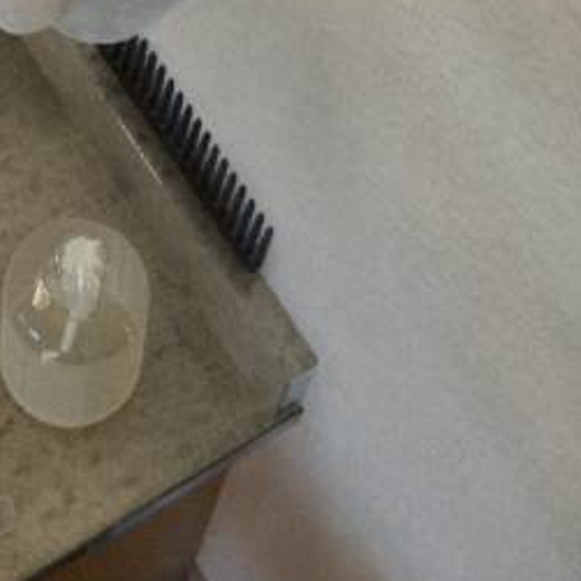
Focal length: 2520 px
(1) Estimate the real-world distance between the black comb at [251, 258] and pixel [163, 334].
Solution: Roughly 0.11 m
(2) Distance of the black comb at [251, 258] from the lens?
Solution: Roughly 1.24 m
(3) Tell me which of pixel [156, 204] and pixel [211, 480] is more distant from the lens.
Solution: Pixel [211, 480]
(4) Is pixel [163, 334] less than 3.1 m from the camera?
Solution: Yes
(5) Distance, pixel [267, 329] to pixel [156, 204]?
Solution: Roughly 0.10 m
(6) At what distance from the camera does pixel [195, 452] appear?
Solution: Roughly 1.31 m
